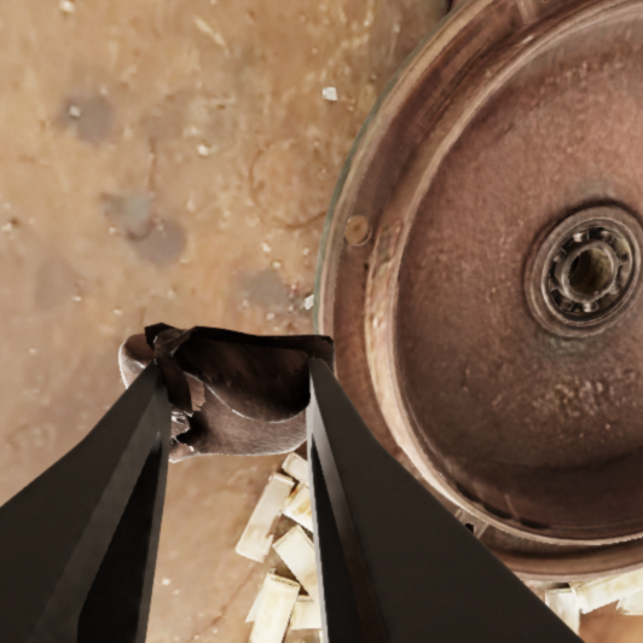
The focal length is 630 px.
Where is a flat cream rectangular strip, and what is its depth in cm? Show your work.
Location: (277, 490)
Opposite edges: (248, 558), (287, 476)
Size in the image = √((287 − 248)² + (558 − 476)²) = 91 px
True size ≈ 3.4 cm
Depth = focal length × true size ÷ size in the image = 630 × 3.4 ÷ 91 = 23.5 cm
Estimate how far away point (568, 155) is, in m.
0.198
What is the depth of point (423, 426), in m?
0.200
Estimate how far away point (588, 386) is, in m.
0.224
